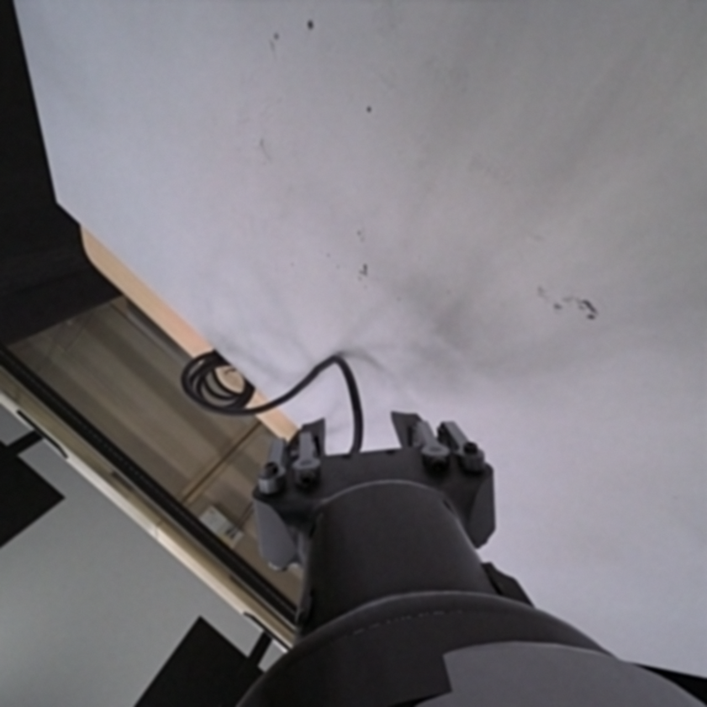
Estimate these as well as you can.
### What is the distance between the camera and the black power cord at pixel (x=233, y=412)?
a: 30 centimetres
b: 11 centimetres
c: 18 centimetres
a

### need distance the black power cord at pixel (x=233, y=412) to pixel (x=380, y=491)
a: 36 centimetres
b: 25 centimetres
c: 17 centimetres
b

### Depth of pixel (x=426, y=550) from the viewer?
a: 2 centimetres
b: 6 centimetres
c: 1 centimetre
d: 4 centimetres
b

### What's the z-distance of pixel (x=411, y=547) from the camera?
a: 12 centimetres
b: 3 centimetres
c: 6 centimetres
c

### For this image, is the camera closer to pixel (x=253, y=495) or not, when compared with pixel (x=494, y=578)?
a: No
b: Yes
a

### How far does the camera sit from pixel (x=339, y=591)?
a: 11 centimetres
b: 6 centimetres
b

